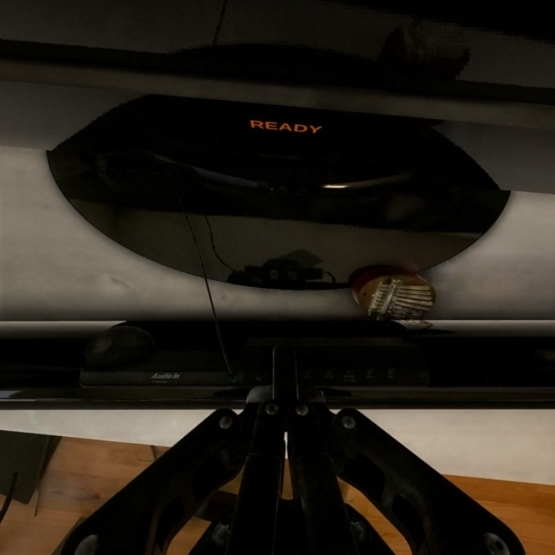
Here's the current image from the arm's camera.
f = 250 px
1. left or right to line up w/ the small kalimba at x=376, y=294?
right
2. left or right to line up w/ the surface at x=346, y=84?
right
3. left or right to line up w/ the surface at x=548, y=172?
right
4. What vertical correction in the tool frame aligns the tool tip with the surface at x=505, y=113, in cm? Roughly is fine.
You'd move 13 cm up.
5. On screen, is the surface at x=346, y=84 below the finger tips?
No.
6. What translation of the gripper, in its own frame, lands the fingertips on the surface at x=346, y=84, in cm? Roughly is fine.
It's 2 cm right, 14 cm up and 1 cm forward.
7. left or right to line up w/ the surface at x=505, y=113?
right
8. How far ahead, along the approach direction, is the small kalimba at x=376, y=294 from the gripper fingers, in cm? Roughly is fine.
About 7 cm, forward only.
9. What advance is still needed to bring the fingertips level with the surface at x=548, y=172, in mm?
Roughly 45 mm.
